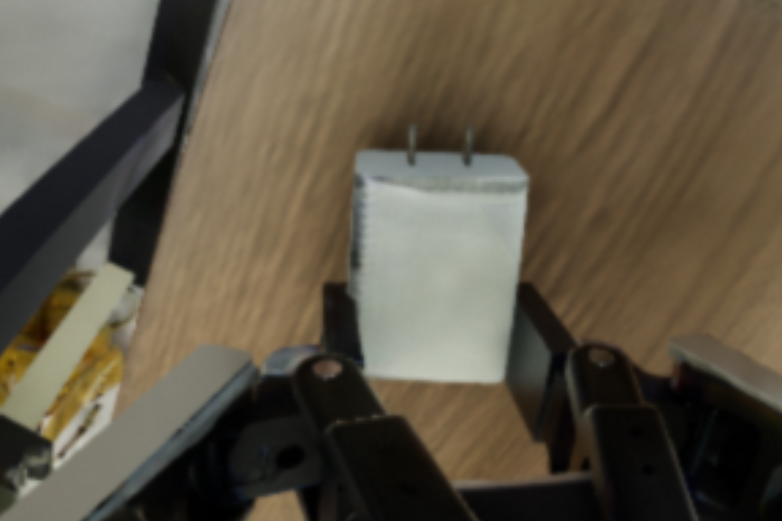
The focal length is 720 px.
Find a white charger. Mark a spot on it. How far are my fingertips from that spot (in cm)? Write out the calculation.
Where the fingertips would meet: at (420, 318), depth: about 16.9 cm
White charger: at (435, 324), depth: about 15.3 cm
Forward = object depth - fingertip depth = 15.3 - 16.9 = -1.6 cm
Right of the fingertips: about 0.1 cm
Down from the fingertips: about -0.1 cm
Total distance = sqrt(forward^2 + right^2 + down^2) = sqrt((-1.6)^2 + 0.1^2 + (-0.1)^2) = 1.6 cm
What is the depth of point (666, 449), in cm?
8.8
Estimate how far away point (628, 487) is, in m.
0.081
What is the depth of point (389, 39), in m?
0.160
